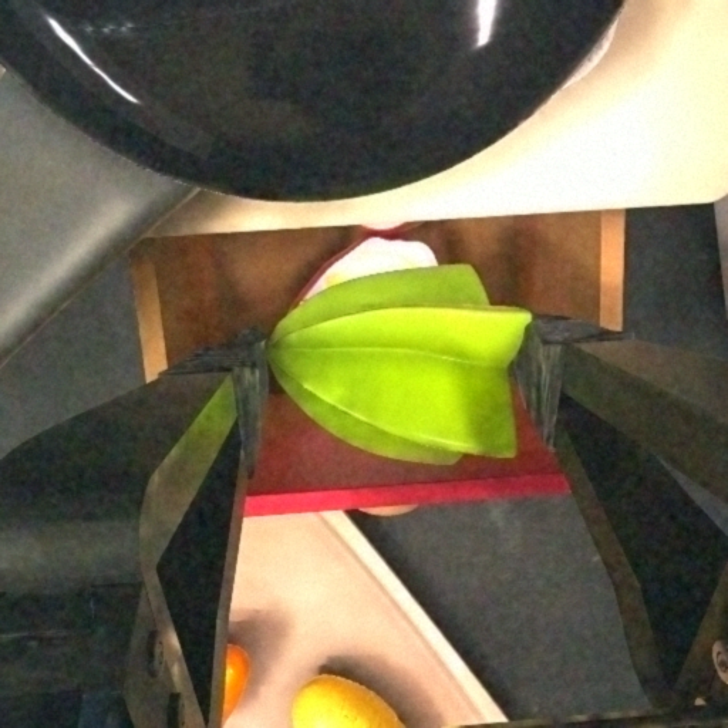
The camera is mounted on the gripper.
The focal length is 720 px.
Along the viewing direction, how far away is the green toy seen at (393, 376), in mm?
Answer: That's 138 millimeters.
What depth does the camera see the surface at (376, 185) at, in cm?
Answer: 11.1 centimeters from the camera.
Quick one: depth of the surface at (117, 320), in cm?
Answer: Roughly 26.0 centimeters from the viewpoint.
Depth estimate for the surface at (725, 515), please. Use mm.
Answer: Around 288 millimeters.
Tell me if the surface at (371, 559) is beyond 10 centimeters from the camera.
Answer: yes
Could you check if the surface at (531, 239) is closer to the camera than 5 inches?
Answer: no
